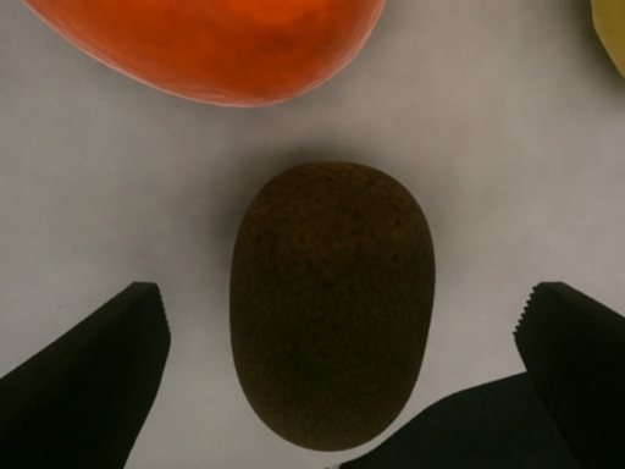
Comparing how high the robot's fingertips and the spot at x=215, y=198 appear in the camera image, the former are lower.
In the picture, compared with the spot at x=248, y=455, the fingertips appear higher.
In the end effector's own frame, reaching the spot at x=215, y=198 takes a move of 3.9 centimeters left, 1.7 centimeters up and 3.2 centimeters forward.
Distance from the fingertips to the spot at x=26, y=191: 9.8 centimeters.
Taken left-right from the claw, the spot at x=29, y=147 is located 8.7 centimeters left.
